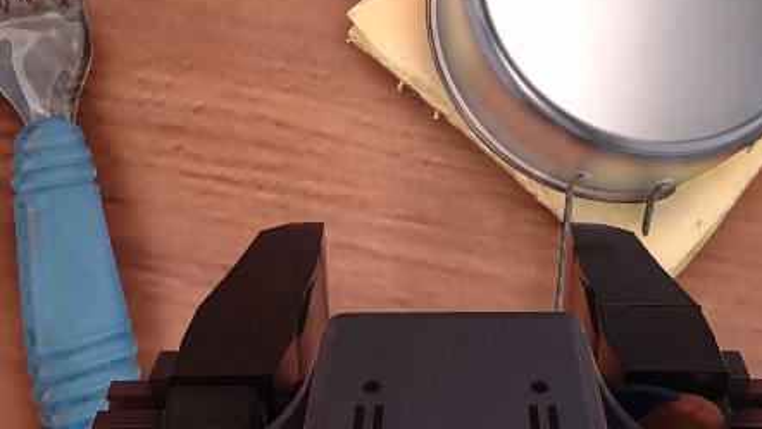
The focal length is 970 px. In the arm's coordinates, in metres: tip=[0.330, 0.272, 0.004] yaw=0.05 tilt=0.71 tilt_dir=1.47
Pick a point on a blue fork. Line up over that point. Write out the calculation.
Blue fork: at (64, 238)
Going straight down, the gripper lands at: (412, 293)
Offset right in the image ≈ -0.079 m
Offset up in the image ≈ 0.009 m
Image right, in the arm's axes = (cos(yaw), sin(yaw)) = (cos(0.05), sin(0.05)) = (0.999, 0.050)
Image up, in the arm's axes = (-sin(yaw), cos(yaw)) = (-0.050, 0.999)
Move = offset right × image right + offset up × image up = -0.079 × (0.999, 0.050) + 0.009 × (-0.050, 0.999) = (-0.079, 0.005) m
New position = tip + move = (0.330, 0.272) + (-0.079, 0.005) = (0.251, 0.277) m
Distance to move = √((-0.079)² + 0.005²) = 0.079 m
Lined up before moving (within 0.02 m)? 0.079 ≥ 0.02, so no
